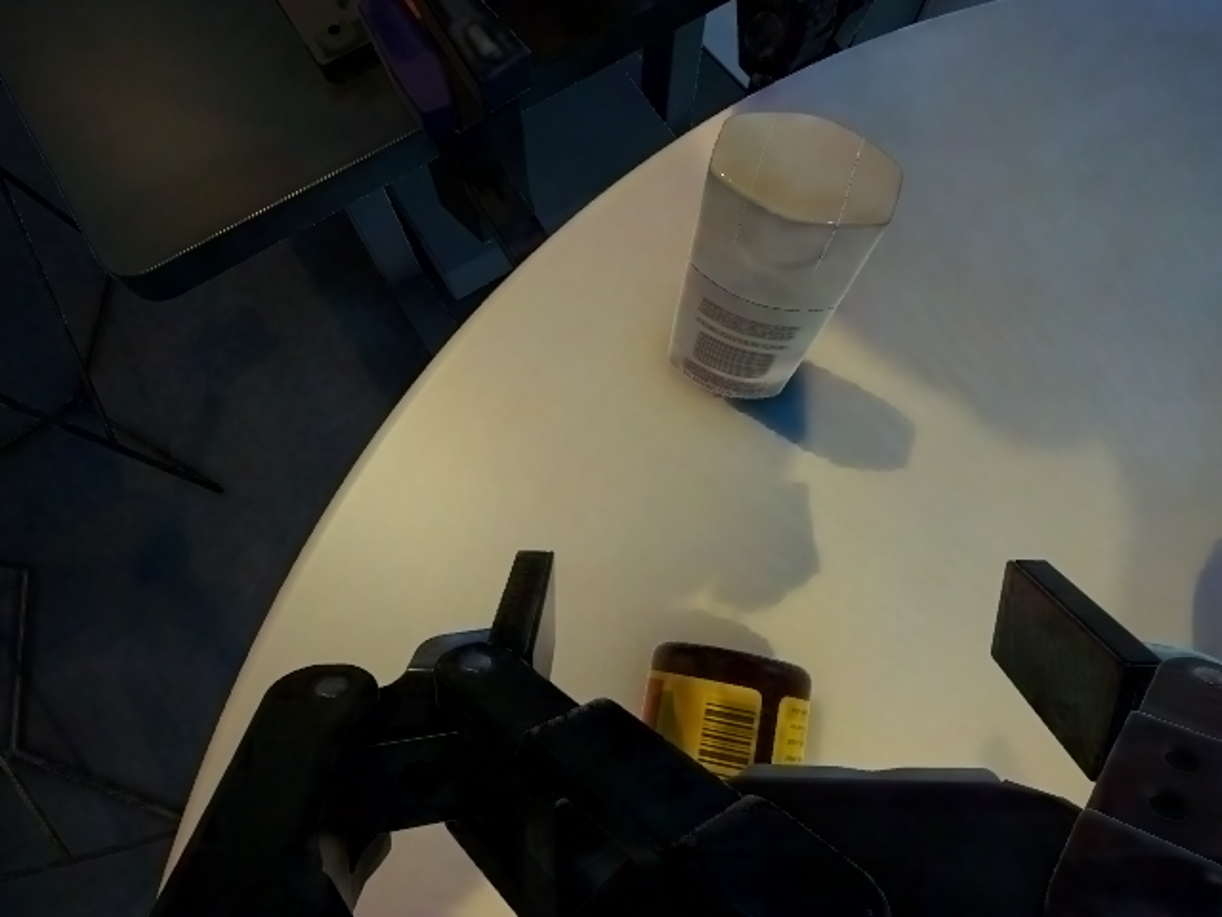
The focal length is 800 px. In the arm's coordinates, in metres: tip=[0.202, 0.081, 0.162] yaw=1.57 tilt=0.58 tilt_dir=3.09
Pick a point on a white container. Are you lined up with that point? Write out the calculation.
White container: at (709, 341)
Going straight down, the gripper lands at: (698, 612)
Gap right in the picture ≈ 0.000 m
Gap up in the picture ≈ 0.084 m
Picture right, in the arm's axes = (cos(yaw), sin(yaw)) = (cos(1.57), sin(1.57)) = (0.001, 1.000)
Picture up, in the arm's axes = (-sin(yaw), cos(yaw)) = (-1.000, 0.001)
Move = gap right × picture right + gap up × picture up = 0.000 × (0.001, 1.000) + 0.084 × (-1.000, 0.001) = (-0.084, 0.000) m
Goal = tip + move = (0.202, 0.081) + (-0.084, 0.000) = (0.118, 0.081) m
Distance to move = √((-0.084)² + 0.000²) = 0.084 m
Lined up (within 0.02 m)? 0.084 ≥ 0.02, so no
